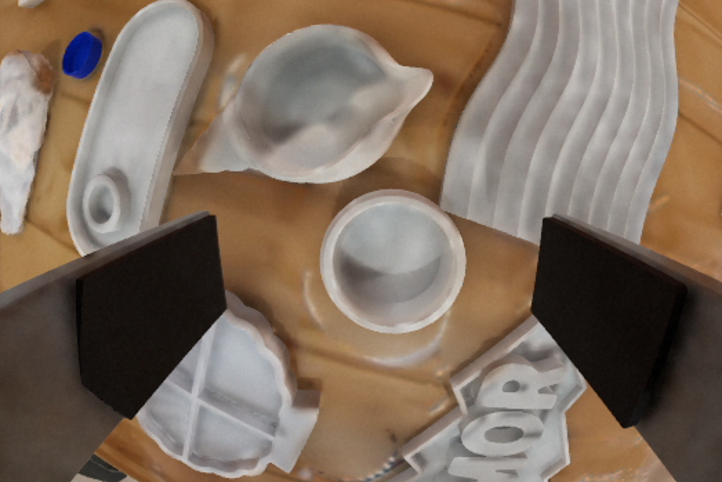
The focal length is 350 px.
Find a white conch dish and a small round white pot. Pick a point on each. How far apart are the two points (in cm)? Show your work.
White conch dish: pixel (323, 123), depth ≈ 15.5 cm
Small round white pot: pixel (374, 285), depth ≈ 15.5 cm
Difference in the image plane ≈ 7.6 cm
Depth difference = 15.5 - 15.5 = 0.0 cm
Total distance = √(difference in the image plane² + depth difference²) = √(7.6² + 0.0²) = 7.6 cm
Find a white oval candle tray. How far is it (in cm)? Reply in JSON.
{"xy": [116, 166], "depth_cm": 15.8}
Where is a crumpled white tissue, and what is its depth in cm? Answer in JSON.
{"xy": [4, 147], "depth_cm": 13.8}
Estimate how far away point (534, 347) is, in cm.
15.6
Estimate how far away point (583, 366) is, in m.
0.06
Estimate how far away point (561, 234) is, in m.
0.08
